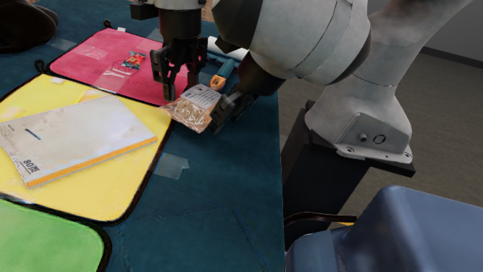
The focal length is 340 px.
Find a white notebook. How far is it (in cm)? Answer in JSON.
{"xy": [73, 133], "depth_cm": 53.9}
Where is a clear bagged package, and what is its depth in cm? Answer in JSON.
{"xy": [201, 98], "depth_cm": 62.2}
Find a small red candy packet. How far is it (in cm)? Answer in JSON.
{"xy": [135, 62], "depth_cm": 76.3}
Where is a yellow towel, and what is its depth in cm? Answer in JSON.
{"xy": [111, 186], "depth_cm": 48.0}
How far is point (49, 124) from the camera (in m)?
0.545
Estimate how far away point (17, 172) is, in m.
0.465
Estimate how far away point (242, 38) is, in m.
0.358
